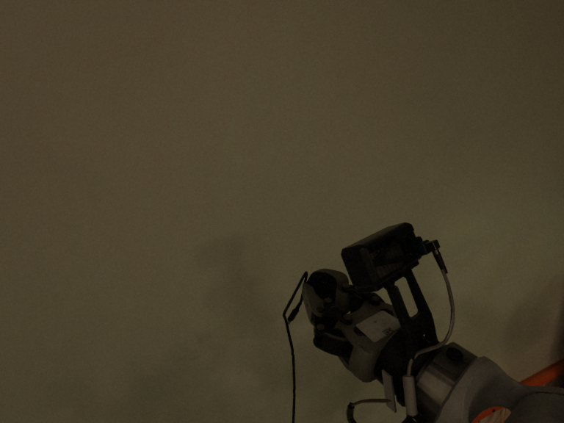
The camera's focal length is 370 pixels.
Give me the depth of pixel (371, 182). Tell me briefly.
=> From the lens, pixel (371, 182) is about 0.694 m away.
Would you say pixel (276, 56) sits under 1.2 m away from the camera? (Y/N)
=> Y.
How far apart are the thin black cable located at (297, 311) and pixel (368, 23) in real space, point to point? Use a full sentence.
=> Measured in 3D, the distance from the thin black cable located at (297, 311) to pixel (368, 23) is 0.456 m.
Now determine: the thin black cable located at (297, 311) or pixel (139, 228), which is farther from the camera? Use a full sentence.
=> Given the thin black cable located at (297, 311) and pixel (139, 228), the farther one from the lens is pixel (139, 228).
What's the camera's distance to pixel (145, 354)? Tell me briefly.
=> Pixel (145, 354) lies at roughly 0.610 m from the camera.
